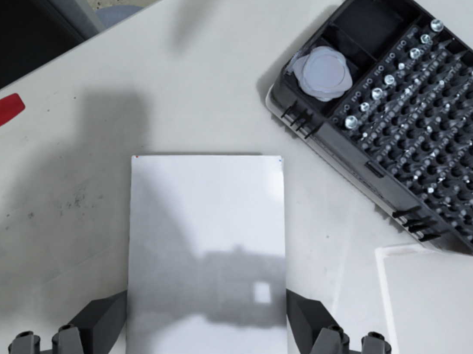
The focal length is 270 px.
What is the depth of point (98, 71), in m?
0.197
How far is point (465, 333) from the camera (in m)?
0.180
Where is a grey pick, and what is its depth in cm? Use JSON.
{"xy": [337, 77], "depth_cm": 16.1}
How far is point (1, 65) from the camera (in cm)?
29.4
